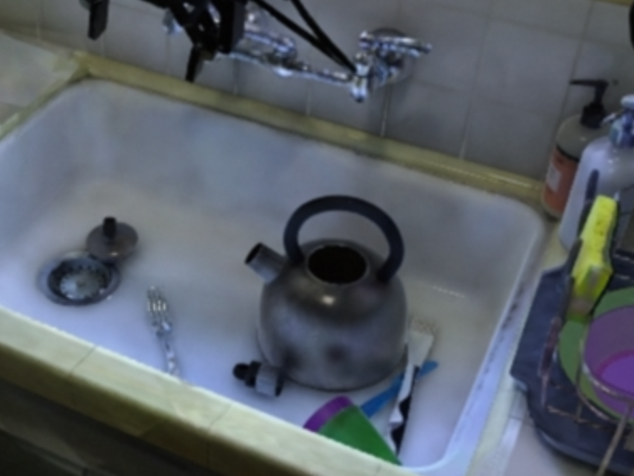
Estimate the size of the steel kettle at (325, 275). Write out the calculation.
Physical span ≈ 24.6 cm
Edges: (321, 197), (333, 393)
Apparent span = sqrt((333 - 321)^2 + (393 - 197)^2) = 196 px
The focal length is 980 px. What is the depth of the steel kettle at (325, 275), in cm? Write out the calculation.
Depth = focal length * physical span / apparent span = 980 * 24.6 / 196 = 123.0 cm
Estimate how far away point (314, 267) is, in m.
1.326
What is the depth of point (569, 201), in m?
1.130
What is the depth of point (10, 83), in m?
1.415
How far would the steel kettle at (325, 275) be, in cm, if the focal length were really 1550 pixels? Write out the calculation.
Depth = focal length * physical span / apparent span = 1550 * 24.6 / 196 = 194.5 cm
